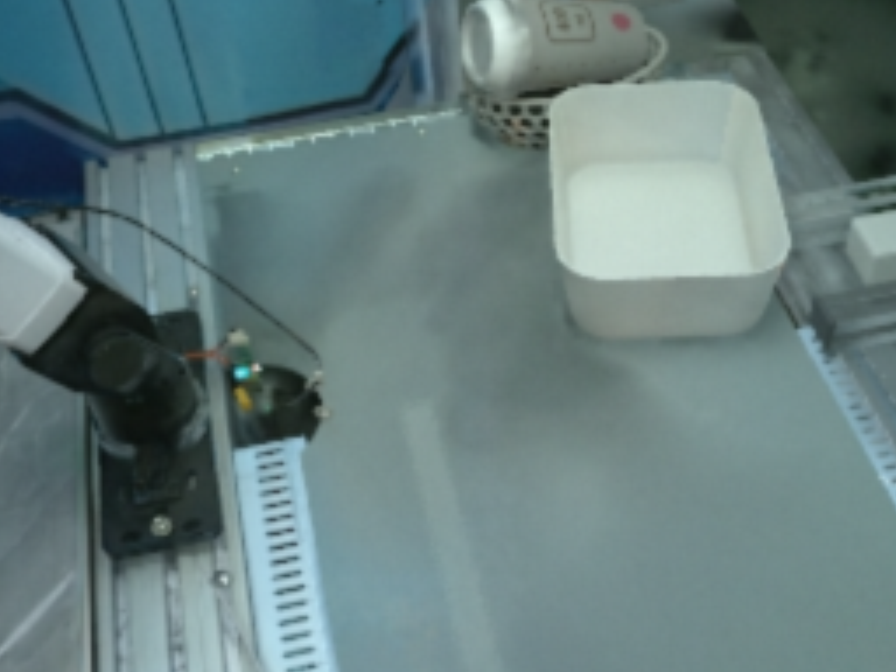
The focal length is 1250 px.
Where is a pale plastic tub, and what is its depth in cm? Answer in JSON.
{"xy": [694, 183], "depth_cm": 98.5}
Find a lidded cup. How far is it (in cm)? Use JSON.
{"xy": [575, 50], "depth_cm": 94.8}
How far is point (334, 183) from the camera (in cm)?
99.4
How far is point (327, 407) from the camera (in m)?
0.819
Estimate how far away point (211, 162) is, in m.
1.013
